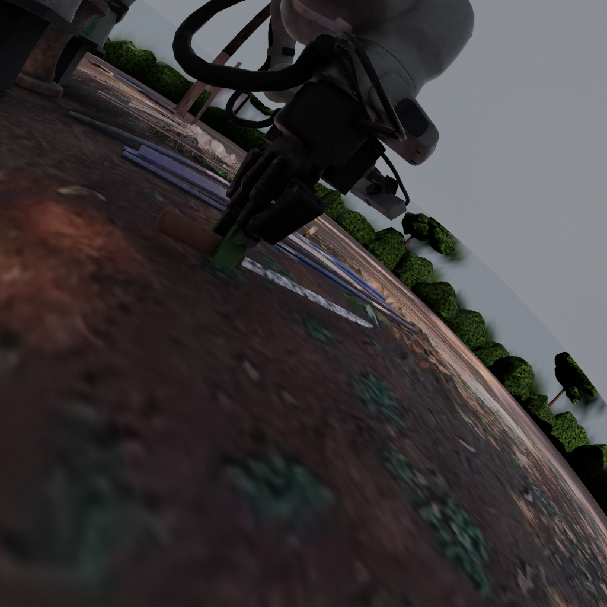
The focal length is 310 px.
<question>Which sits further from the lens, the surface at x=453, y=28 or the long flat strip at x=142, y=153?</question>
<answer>The long flat strip at x=142, y=153</answer>
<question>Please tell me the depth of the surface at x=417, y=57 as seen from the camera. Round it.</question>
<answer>19 centimetres</answer>
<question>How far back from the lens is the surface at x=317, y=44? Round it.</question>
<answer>18 centimetres</answer>
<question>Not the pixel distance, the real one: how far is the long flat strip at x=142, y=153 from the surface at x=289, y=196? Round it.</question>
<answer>36 centimetres</answer>
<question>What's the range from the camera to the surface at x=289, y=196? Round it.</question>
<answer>21 centimetres</answer>
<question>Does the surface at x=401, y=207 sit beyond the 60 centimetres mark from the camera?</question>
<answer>No</answer>
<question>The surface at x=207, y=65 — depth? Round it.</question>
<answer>21 centimetres</answer>
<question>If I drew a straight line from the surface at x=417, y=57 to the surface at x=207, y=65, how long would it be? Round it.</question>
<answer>18 centimetres</answer>
